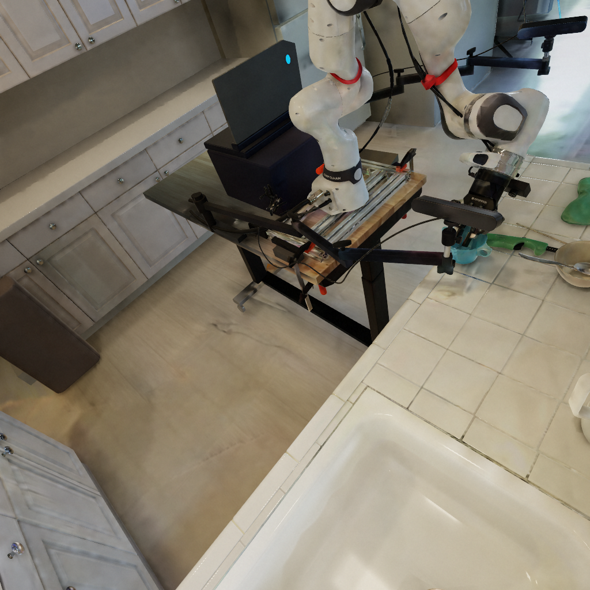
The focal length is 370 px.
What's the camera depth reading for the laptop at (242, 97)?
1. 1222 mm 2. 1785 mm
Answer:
1. 1222 mm
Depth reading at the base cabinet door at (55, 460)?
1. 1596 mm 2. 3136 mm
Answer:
1. 1596 mm
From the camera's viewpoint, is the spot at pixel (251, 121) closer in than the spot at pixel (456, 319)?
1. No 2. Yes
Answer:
1. No
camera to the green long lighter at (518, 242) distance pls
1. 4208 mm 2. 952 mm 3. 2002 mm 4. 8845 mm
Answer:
2. 952 mm
